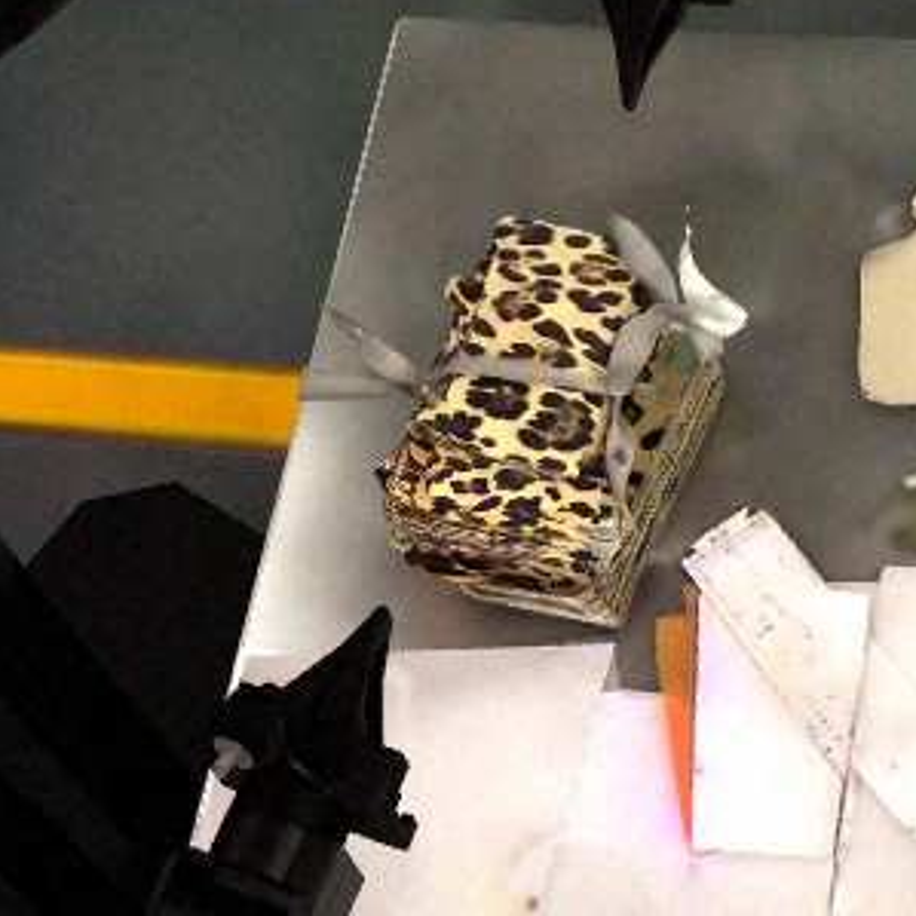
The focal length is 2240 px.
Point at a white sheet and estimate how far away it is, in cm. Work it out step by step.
Pixel: (758, 700)
Endpoints: (763, 854), (780, 588)
Size in pixels = sqrt((780 - 763)^2 + (854 - 588)^2) = 267 px
Physical size ≈ 16.4 cm
Distance from the camera = focal length * physical size / size in pixels = 2240 * 16.4 / 267 = 137.6 cm
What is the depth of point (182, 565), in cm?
197.0
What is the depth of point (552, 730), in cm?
132.1
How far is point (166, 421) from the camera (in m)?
2.33
